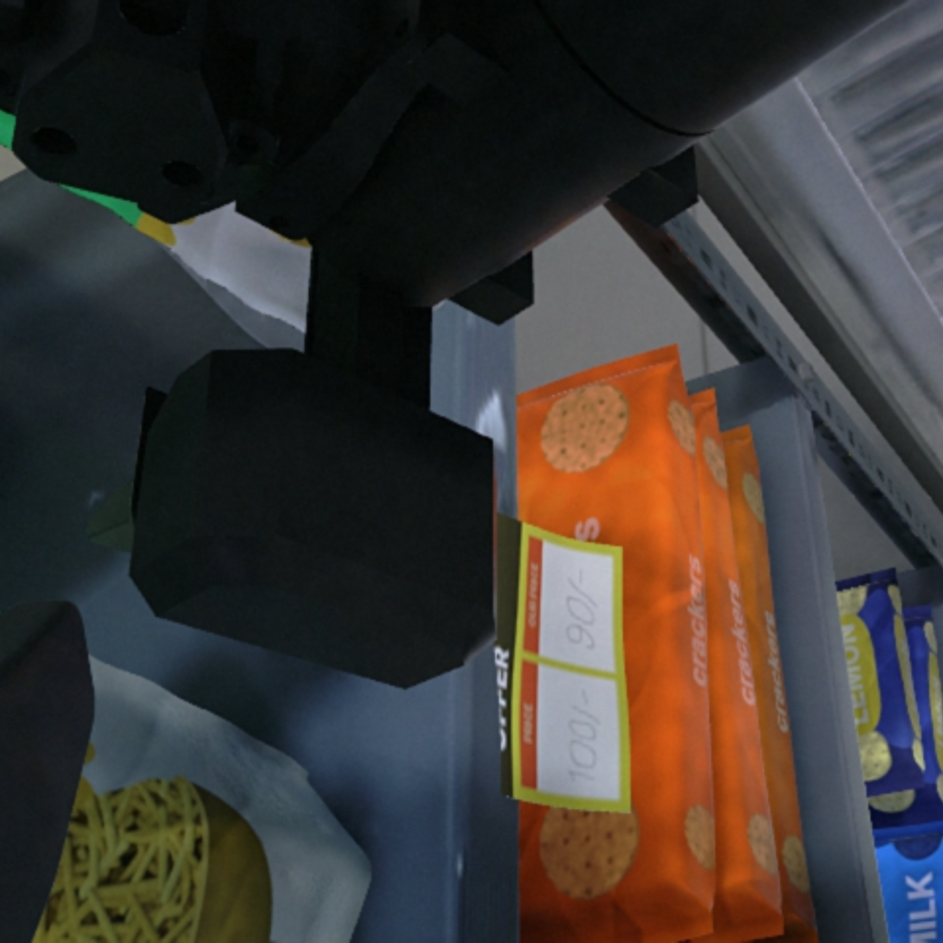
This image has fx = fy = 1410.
end-effector offset to point (411, 152) = left by 24 mm, up by 14 mm, forward by 136 mm
end-effector offset to point (274, 733) = left by 90 mm, down by 221 mm, forward by 324 mm
lateral correction for point (319, 268) = left by 44 mm
